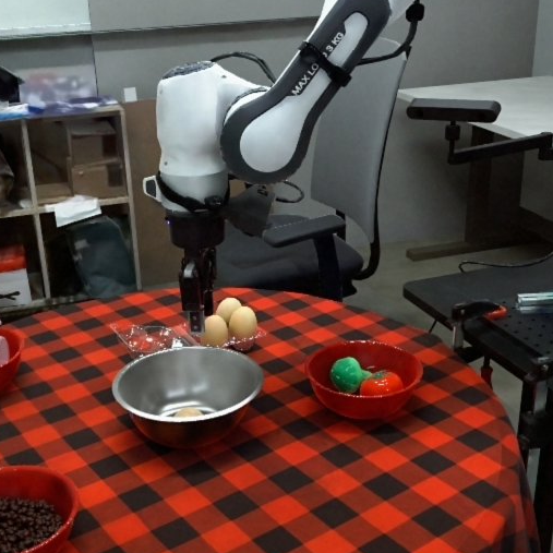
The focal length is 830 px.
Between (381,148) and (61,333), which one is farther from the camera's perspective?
(381,148)

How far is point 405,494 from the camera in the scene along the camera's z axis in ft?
3.21

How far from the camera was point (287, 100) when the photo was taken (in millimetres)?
942

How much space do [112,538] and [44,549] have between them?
99 millimetres

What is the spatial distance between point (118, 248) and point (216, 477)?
2.13 metres

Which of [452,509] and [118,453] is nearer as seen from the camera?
[452,509]

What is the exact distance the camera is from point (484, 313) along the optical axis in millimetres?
1345

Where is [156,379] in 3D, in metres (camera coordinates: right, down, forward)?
(-0.168, 0.144, 1.161)

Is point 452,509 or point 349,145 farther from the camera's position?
point 349,145

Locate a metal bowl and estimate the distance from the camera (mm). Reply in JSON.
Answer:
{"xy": [149, 398], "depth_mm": 1150}

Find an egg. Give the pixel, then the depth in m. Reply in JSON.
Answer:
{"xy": [247, 320], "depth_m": 1.300}

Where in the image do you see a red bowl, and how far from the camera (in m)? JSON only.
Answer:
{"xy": [10, 483], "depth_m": 0.949}

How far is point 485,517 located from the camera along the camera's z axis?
0.94 meters

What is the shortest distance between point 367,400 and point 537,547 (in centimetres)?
31.5

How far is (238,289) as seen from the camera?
1555mm

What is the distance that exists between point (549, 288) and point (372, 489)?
0.66 meters

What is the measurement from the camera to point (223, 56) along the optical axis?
1.07m

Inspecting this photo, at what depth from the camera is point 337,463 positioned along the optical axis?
3.411ft

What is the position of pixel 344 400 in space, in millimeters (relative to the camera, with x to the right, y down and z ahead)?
(89, 163, 1095)

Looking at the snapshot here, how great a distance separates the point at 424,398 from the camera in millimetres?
1180
